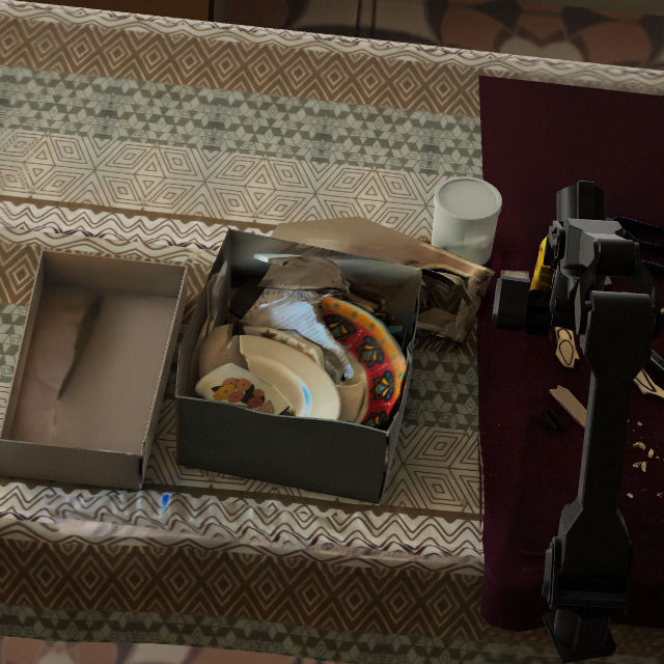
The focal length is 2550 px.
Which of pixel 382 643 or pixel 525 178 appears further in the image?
pixel 525 178

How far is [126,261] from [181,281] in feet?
0.234

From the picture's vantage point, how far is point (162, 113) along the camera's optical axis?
133.98 inches

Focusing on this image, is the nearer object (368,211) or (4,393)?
(4,393)

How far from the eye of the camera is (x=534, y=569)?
2830 mm

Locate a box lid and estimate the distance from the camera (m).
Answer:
(102, 390), 2.990 m

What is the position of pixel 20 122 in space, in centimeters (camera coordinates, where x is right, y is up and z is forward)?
(-41.2, 27.6, 336.5)

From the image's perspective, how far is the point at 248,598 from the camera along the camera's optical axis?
2902 mm

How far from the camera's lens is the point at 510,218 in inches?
129.54

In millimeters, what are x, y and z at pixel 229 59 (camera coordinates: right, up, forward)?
(-141, 375, 3504)

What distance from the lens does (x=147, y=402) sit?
117.39 inches

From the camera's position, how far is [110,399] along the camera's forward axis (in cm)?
298.0

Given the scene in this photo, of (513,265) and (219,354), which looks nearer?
(219,354)

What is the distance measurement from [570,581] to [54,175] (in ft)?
3.137

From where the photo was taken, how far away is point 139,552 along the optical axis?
2.854m

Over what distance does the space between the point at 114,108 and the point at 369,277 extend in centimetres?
53.6

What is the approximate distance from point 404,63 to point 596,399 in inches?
40.02

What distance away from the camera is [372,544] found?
2.845 metres
